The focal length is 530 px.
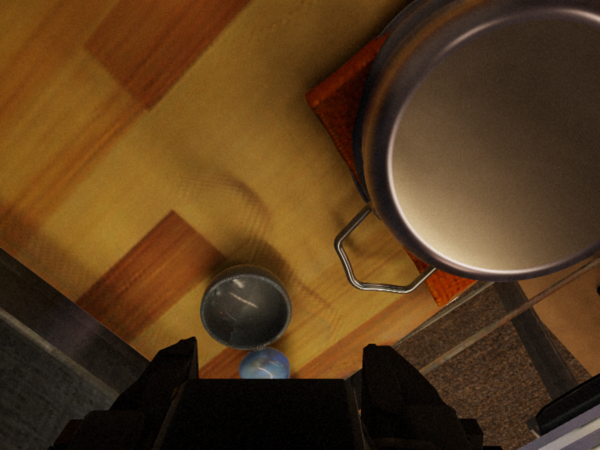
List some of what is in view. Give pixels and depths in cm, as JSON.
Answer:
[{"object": "grey scoop", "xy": [240, 294], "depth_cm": 21.5}]

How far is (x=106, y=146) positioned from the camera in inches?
7.60

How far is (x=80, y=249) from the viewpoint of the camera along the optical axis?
0.699 ft

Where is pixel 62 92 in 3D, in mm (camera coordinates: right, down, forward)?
(-83, -46, 185)

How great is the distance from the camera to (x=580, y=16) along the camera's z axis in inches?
5.18

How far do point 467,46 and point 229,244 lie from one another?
115 mm

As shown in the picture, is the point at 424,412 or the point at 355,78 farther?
the point at 355,78

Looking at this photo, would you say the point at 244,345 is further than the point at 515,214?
Yes

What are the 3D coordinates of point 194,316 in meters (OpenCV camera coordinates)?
(-0.045, 0.039, 0.225)

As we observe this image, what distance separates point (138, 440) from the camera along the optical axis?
110mm

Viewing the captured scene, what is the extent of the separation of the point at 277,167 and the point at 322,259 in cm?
4.2

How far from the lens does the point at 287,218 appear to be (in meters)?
0.202

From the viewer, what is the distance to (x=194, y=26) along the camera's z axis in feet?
0.568

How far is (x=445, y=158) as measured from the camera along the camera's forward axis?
0.490 feet

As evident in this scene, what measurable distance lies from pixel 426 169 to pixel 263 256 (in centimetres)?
8.3

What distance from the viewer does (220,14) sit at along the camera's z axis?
17.1 cm

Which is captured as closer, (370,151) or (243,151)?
(370,151)

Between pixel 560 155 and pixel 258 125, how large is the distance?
0.097 m
